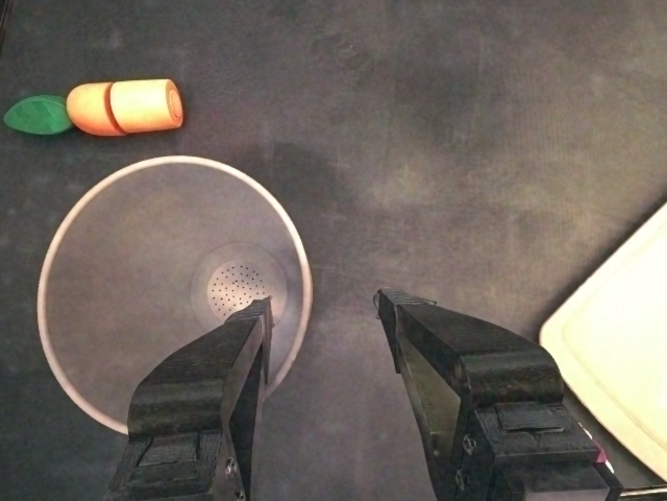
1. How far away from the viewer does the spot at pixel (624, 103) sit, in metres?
Approximately 0.27 metres
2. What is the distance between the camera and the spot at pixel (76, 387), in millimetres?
Approximately 148 millimetres
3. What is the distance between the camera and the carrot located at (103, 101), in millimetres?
Approximately 240 millimetres
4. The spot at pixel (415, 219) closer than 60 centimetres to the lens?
Yep
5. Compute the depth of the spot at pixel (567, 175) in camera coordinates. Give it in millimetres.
Approximately 265 millimetres
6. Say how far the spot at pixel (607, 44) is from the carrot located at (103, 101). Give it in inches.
Approximately 15 inches
